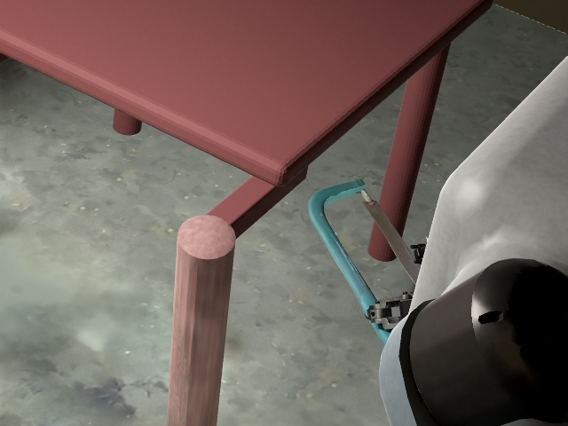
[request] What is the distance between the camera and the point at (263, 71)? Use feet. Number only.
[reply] 5.6
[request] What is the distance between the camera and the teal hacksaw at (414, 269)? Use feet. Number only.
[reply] 6.2
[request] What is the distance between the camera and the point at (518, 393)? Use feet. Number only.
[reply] 2.8
